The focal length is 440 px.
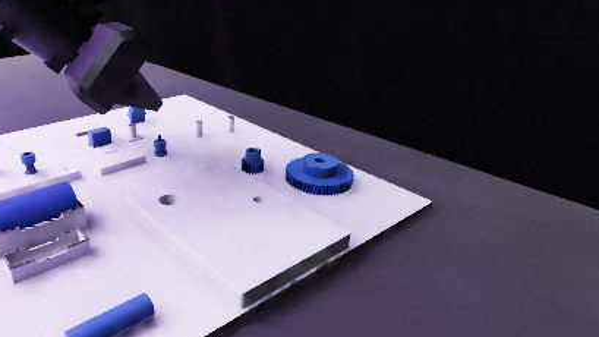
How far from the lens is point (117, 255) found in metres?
0.29

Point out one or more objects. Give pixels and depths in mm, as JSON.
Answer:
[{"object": "blue round disc", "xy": [321, 182], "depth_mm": 401}, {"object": "small blue cylinder", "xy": [116, 318], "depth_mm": 223}, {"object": "large blue cylinder", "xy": [44, 200], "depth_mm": 289}]

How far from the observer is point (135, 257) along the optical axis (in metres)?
0.29

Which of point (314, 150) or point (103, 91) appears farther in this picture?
point (314, 150)

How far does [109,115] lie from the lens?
1.747 ft

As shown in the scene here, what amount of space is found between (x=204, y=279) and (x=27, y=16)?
0.746ft

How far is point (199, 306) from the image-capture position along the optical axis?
0.26 meters

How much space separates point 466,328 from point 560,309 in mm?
69

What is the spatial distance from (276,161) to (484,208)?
0.621 ft

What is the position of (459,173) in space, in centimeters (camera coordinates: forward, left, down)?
(48.2, -15.3, 0.6)

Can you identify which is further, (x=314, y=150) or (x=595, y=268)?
(x=314, y=150)

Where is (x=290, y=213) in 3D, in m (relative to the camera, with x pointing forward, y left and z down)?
(0.342, 0.010, 0.035)

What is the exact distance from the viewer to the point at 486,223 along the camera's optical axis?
0.40 meters

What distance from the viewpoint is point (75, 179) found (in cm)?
37.6

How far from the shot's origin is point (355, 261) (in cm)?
33.0

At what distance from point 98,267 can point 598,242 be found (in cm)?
37.9

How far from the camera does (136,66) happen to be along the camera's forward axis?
0.959 feet
